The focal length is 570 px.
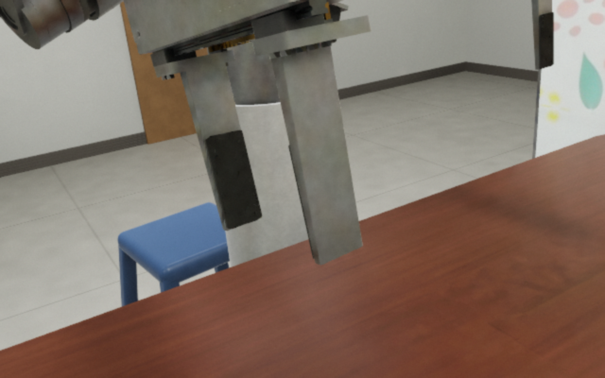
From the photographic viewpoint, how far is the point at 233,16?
0.711 feet

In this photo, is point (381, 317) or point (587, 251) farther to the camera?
point (587, 251)

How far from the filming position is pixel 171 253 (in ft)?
4.113

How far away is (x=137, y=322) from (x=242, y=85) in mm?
303

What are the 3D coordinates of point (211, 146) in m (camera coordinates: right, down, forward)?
(-0.049, -0.023, 0.306)

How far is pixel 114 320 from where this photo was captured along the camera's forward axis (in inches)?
20.70

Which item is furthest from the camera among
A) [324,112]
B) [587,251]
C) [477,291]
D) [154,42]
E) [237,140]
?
[587,251]

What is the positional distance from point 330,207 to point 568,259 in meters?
0.410

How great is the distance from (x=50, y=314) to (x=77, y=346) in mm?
1599

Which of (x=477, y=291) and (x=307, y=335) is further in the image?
(x=477, y=291)

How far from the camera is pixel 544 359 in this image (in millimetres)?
429

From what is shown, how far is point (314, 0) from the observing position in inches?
7.44

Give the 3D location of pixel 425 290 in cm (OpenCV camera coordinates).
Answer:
(11.4, 9.4, 52.9)

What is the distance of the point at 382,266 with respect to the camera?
1.888 ft

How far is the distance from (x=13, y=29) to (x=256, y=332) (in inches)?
12.54

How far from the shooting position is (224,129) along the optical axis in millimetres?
312

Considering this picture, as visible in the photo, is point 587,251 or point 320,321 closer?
point 320,321

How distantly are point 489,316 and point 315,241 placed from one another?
0.303m

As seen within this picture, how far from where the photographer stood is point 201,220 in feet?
4.608

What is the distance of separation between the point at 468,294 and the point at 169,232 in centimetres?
95.7

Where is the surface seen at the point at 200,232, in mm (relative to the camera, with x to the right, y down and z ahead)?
(-238, 103, 1340)

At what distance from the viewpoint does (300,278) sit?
568 millimetres

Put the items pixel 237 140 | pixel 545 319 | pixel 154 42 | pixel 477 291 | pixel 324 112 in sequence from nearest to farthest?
1. pixel 324 112
2. pixel 154 42
3. pixel 237 140
4. pixel 545 319
5. pixel 477 291
